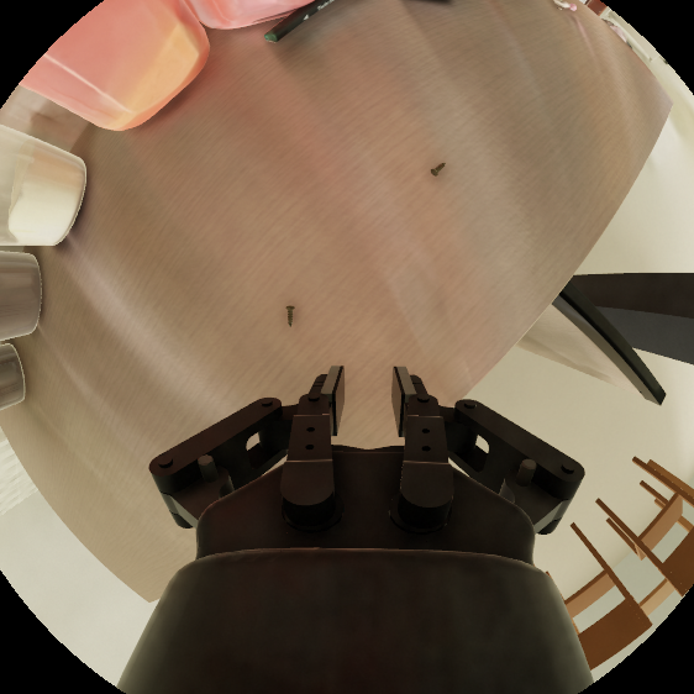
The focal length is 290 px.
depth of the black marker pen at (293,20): 13 cm
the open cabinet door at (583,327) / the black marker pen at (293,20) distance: 47 cm
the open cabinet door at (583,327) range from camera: 29 cm
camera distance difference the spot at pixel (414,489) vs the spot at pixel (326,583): 3 cm
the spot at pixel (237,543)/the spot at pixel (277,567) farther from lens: The spot at pixel (237,543)
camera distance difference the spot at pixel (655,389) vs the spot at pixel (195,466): 19 cm
